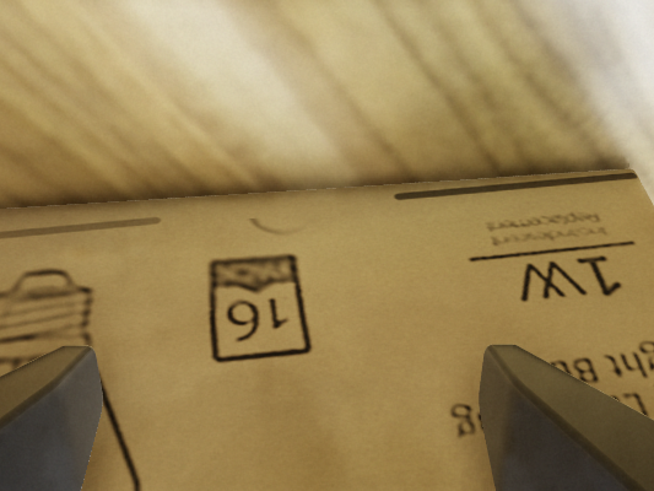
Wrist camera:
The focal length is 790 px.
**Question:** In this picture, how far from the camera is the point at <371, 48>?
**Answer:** I'd estimate 0.144 m.

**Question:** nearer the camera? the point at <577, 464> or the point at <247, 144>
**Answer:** The point at <577, 464>, it seems.

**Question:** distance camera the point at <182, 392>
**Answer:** Its depth is about 0.136 m.

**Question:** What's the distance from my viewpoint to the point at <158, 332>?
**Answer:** Maybe 0.144 m.

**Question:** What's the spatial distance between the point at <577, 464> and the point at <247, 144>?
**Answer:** Estimated: 0.101 m.

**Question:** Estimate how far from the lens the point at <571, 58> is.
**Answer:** The camera is 0.151 m from the point at <571, 58>.

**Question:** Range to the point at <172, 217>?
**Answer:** Roughly 0.162 m.

